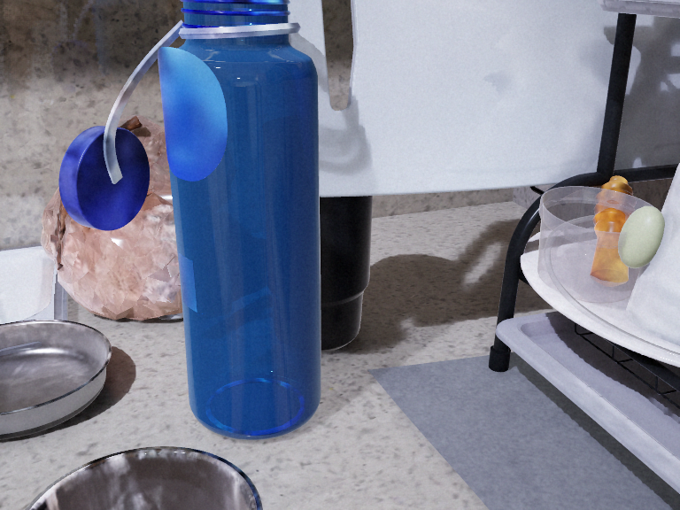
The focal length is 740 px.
Please give distance of the blue water bottle at (238, 50) from the steel bowl at (41, 384). (Unit: mm) Answer in a sentence. My estimate is 303 millimeters.
Please give distance of the spot at pixel (452, 98) from the spot at pixel (305, 41). (Unit: mm) Answer in a sentence. My estimate is 109 millimeters.
Please give distance of the spot at pixel (269, 495) from the spot at pixel (122, 59). (Unit: mm) Answer in a sentence. My estimate is 482 millimeters.
Please give distance of the spot at pixel (431, 229) from the spot at pixel (149, 392). (Unit: mm) Answer in a sentence. My estimate is 432 millimeters.
